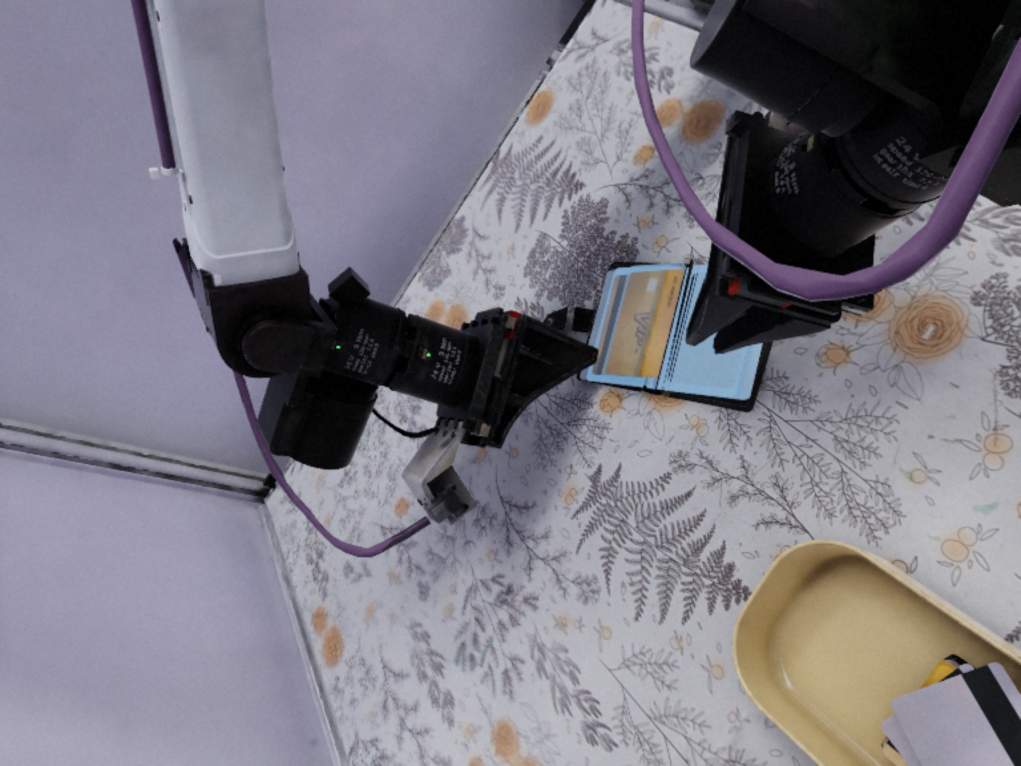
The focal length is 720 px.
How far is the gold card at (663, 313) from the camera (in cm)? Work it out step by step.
Real size ~ 8.5 cm
Edge pixels: (648, 377), (675, 269)
Apparent size = sqrt((675 - 648)**2 + (377 - 269)**2) = 111 px
Distance from the camera = focal length * real size / apparent size = 720 * 8.5 / 111 = 55.1 cm
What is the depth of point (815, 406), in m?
0.458
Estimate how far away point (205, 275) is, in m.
0.402
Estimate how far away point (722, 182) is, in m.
0.393
